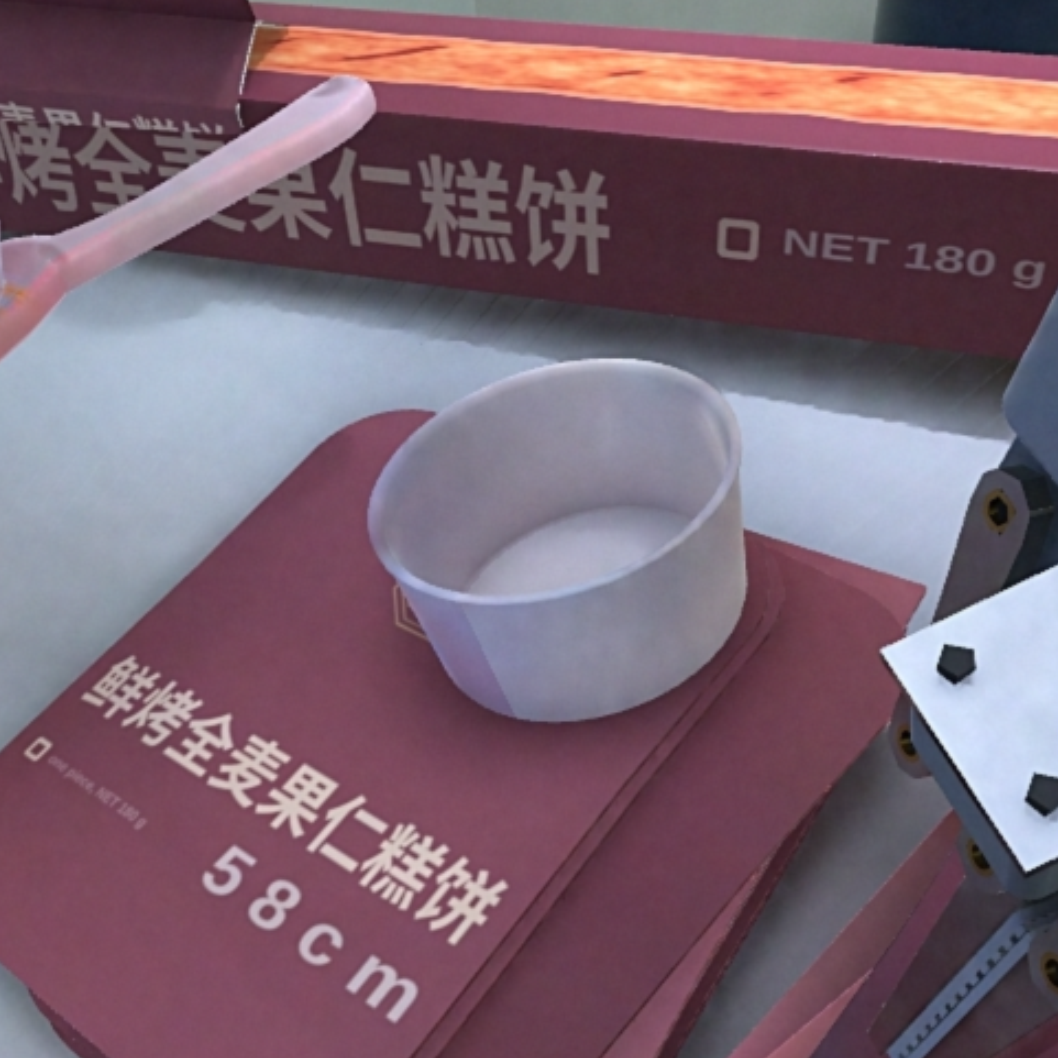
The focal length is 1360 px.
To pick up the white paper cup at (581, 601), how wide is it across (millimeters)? Best guess: 82 mm.
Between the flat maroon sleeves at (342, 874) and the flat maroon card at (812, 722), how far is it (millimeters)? The distance is about 117 mm.
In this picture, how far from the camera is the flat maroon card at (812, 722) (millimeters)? The flat maroon card at (812, 722) sits about 324 mm away.
